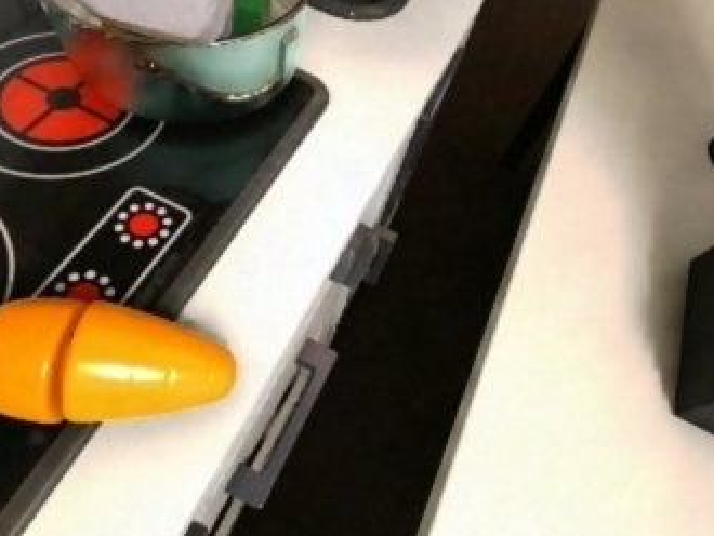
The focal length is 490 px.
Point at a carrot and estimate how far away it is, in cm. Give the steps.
Position in the image: (176, 372)
Edge pixels: (148, 313), (148, 416)
Apparent size = 416 − 313 = 103 px
True size ≈ 3.1 cm
Depth = focal length × true size ÷ apparent size = 490 × 3.1 ÷ 103 = 14.7 cm
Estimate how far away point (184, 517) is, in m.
0.16
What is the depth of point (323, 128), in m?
0.25
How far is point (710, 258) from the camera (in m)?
0.38
